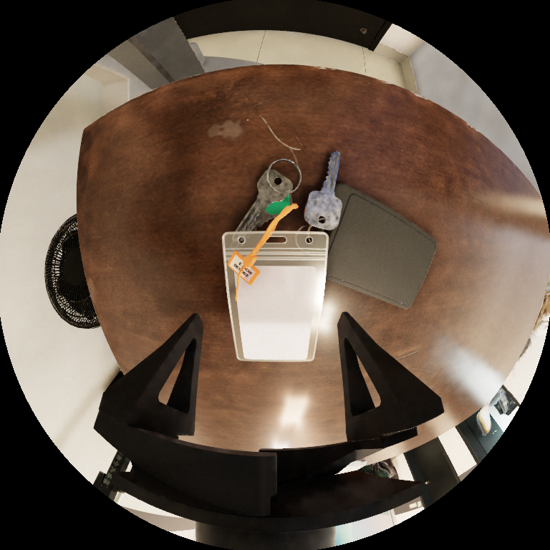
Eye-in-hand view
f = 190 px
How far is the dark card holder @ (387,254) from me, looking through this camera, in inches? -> The camera is 4.8in from the dark card holder @ (387,254).
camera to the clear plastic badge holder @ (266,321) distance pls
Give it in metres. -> Maybe 0.137m.
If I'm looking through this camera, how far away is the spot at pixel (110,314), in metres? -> Approximately 0.147m.
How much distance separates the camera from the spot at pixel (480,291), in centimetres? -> It's 13.7cm away.
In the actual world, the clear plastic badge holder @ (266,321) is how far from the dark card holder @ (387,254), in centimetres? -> roughly 10.1cm
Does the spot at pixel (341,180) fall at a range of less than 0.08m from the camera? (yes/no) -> no
